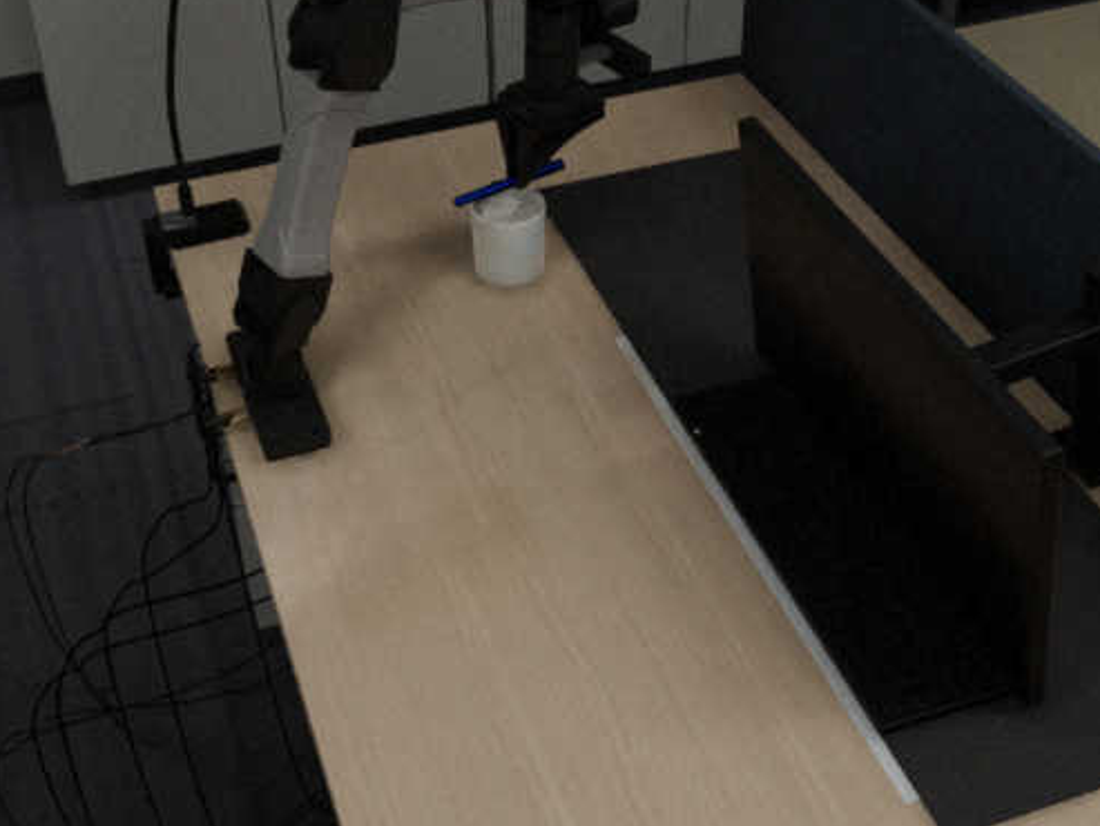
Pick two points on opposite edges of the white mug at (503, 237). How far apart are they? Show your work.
Actual size ≈ 7.8 cm
Edge pixels: (473, 237), (543, 237)
Apparent size = 543 − 473 = 70 px
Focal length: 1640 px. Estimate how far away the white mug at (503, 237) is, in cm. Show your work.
Distance from the camera = focal length × actual size / apparent size = 1640 × 7.8 / 70 = 182.7 cm
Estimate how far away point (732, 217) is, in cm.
192.8
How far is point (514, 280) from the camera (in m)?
1.82
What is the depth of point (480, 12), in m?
3.42
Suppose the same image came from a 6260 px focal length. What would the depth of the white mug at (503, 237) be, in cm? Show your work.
Distance from the camera = focal length × actual size / apparent size = 6260 × 7.8 / 70 = 697.5 cm
